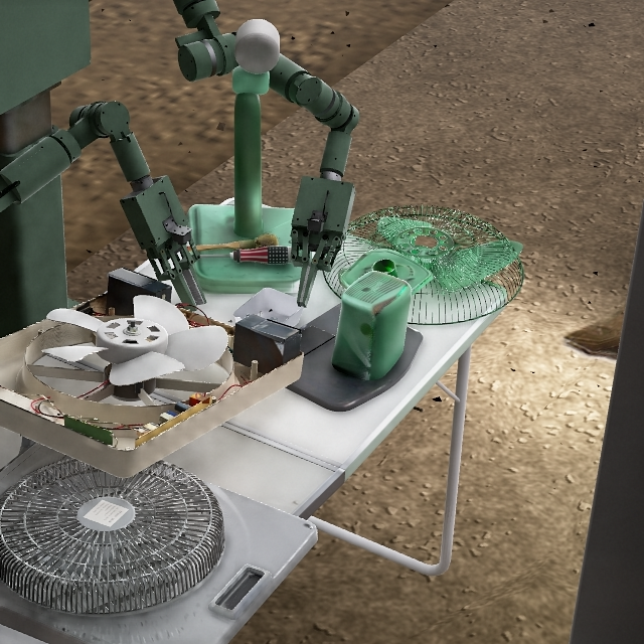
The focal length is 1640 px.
Operator: camera to the green fan motor housing at pixel (356, 351) distance pls
Roughly is fine. Say it as you would aloud.
Robot: two hundred sixty-seven centimetres
Operator: How far from the dark grey flat slab at pixel (340, 394) is the surface at (269, 227)? Roughly is fine. Say it as you would aloud.
Robot: fifty centimetres
Operator: How far are the green fan motor housing at pixel (356, 351) and the white fan blade at pixel (150, 359) from each other? Roughly is fine. Say it as you would aloud.
Robot: thirty-eight centimetres
Operator: Using depth, how far is the surface at (217, 469) from the green wire fan guard at pixel (425, 255)? Roughly is fine. Say it as you would aloud.
Robot: sixty-four centimetres
Operator: Depth check: which is nearer the camera, the white fan blade at pixel (150, 359) or the green wire fan guard at pixel (425, 255)?
Robot: the white fan blade
Operator: In three-dimensional space, how far apart are the surface at (384, 546) and the surface at (19, 640)? Roughly is fine. Say it as you would aloud.
Robot: one hundred thirty-one centimetres
